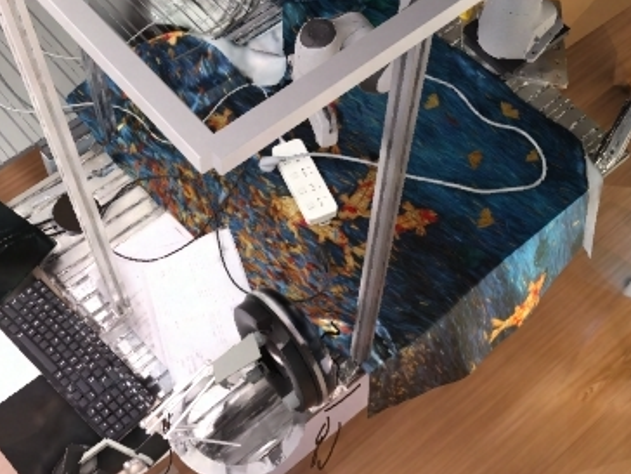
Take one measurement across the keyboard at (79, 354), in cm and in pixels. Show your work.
True size ≈ 12.9 cm
Endpoints: (50, 383), (98, 336)
Size in the image = √((98 - 50)² + (383 - 336)²) = 67 px
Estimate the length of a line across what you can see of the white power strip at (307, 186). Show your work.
True size ≈ 16.8 cm
Endpoints: (293, 159), (326, 223)
Size in the image = √((326 - 293)² + (223 - 159)²) = 72 px
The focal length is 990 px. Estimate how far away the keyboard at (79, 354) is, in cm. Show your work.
Depth = focal length · true size / size in the image = 990 · 12.9 / 67 = 190.6 cm
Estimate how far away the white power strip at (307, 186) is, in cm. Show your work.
Depth = focal length · true size / size in the image = 990 · 16.8 / 72 = 231.0 cm
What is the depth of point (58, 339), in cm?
199.3
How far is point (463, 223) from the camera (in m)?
2.19
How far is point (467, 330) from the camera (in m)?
2.15
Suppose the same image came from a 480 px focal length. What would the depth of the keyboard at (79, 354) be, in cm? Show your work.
Depth = focal length · true size / size in the image = 480 · 12.9 / 67 = 92.4 cm
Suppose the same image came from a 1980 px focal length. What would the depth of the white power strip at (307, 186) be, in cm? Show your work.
Depth = focal length · true size / size in the image = 1980 · 16.8 / 72 = 462.0 cm
